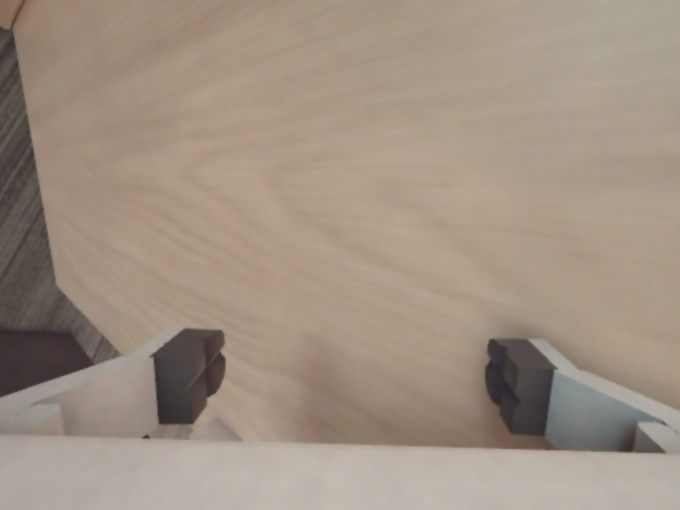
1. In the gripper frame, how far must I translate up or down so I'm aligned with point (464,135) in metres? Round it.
Up 0.07 m.
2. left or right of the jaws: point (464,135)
Right.
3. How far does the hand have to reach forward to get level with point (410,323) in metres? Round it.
0.02 m.
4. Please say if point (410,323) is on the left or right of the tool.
Right.
